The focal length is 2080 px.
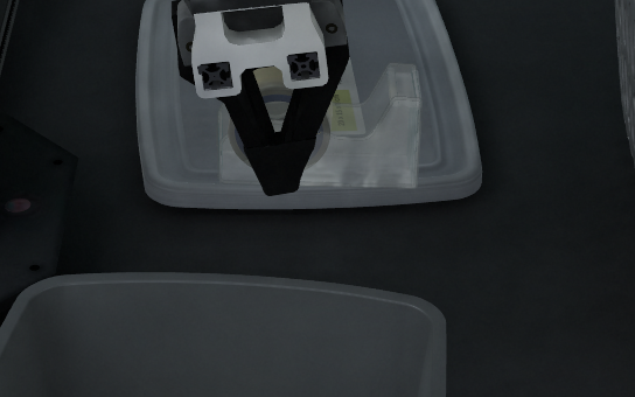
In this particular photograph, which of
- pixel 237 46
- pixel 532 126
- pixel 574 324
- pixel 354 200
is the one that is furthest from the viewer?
pixel 532 126

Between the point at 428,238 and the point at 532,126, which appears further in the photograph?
the point at 532,126

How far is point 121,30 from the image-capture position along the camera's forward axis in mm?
1050

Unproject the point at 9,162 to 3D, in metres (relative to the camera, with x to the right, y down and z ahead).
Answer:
(-0.128, -0.015, 0.867)

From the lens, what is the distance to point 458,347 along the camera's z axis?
825 mm

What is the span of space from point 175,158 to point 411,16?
0.592 feet

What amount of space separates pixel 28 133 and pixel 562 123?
25.4 cm

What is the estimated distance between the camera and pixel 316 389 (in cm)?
73.3

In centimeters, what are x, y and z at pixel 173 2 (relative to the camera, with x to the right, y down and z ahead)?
(-5.1, -7.0, 74.0)

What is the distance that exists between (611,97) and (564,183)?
85 millimetres

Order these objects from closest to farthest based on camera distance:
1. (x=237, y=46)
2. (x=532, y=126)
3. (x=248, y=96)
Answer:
(x=237, y=46)
(x=248, y=96)
(x=532, y=126)

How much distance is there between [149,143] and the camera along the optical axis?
3.061ft

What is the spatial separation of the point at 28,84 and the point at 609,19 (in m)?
0.299

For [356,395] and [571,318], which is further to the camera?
[571,318]

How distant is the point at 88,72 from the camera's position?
3.322 feet

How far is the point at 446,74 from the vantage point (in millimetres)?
996

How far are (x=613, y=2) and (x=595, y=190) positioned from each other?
189mm

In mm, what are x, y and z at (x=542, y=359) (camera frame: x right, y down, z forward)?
(89, 63, 819)

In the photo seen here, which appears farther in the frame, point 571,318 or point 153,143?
point 153,143

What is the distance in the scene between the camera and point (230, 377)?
73.6 centimetres

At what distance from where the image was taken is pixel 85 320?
72.5cm

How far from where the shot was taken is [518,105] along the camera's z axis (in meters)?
0.990

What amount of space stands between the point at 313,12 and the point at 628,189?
0.258 m
